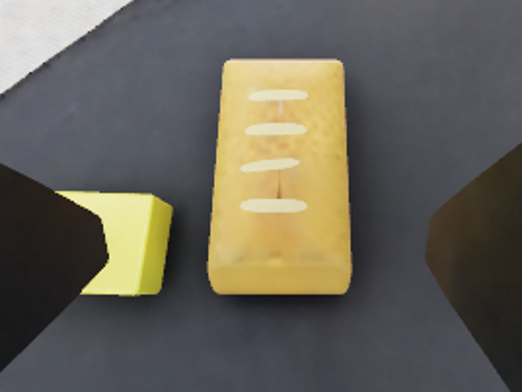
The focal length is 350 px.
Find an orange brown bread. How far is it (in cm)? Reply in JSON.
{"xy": [285, 188], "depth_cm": 11.7}
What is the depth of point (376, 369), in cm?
13.0
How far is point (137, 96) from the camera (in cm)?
16.4
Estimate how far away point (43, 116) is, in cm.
16.0
